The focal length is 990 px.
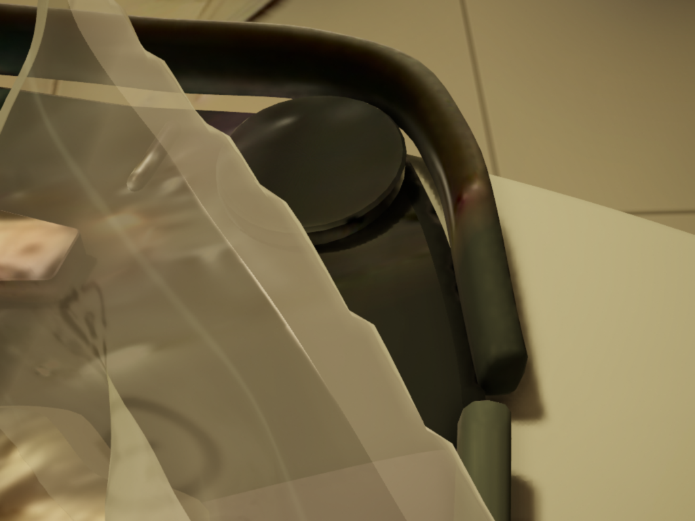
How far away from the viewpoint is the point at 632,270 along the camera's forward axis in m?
0.266

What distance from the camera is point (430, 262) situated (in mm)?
250

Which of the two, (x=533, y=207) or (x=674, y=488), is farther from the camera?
(x=533, y=207)

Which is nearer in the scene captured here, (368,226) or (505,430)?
(505,430)

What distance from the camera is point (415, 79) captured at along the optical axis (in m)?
0.263

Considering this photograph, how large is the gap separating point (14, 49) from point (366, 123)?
0.104m

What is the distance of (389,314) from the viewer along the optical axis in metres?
0.238

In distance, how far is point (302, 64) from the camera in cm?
27.8

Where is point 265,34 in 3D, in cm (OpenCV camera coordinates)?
(-2.3, -6.3, 27.5)

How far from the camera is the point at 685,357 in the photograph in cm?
24.9

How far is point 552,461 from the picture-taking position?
230 millimetres

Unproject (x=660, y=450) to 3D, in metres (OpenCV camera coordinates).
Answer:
(0.074, 0.045, 0.232)

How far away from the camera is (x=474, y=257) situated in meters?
0.234

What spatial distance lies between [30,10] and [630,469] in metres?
0.200

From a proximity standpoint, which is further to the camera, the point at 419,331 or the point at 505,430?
the point at 419,331

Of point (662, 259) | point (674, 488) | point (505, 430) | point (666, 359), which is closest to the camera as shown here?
point (505, 430)

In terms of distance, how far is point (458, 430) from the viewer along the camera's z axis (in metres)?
0.211

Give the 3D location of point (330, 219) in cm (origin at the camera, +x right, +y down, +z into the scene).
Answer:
(-0.4, -1.0, 24.6)

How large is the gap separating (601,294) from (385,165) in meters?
0.067

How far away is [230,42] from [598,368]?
13.2 centimetres

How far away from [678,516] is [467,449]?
5.8 centimetres

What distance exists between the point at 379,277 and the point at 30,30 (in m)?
0.122

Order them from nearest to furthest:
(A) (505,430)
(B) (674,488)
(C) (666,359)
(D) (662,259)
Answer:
(A) (505,430) < (B) (674,488) < (C) (666,359) < (D) (662,259)
